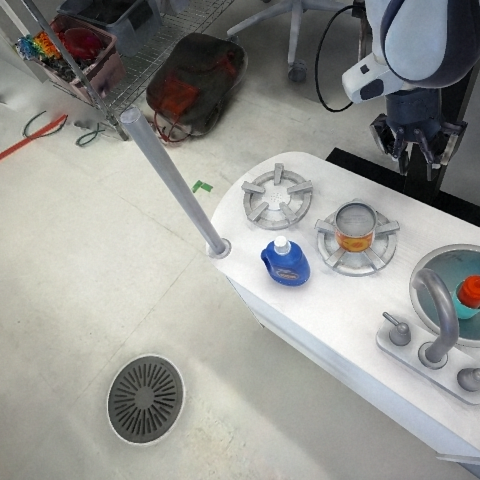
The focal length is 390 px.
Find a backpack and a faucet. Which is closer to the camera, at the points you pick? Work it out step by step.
Backpack: pixel (203, 80), depth ≈ 147.1 cm
Faucet: pixel (418, 282), depth ≈ 49.6 cm
Compare the depths: 49.6 < 147.1
Closer: faucet
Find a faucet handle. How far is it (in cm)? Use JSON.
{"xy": [470, 382], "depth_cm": 49.7}
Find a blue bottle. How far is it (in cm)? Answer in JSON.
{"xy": [286, 272], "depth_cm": 61.1}
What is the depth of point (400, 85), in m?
0.504
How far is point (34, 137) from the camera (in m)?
1.745
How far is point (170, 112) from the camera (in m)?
1.423
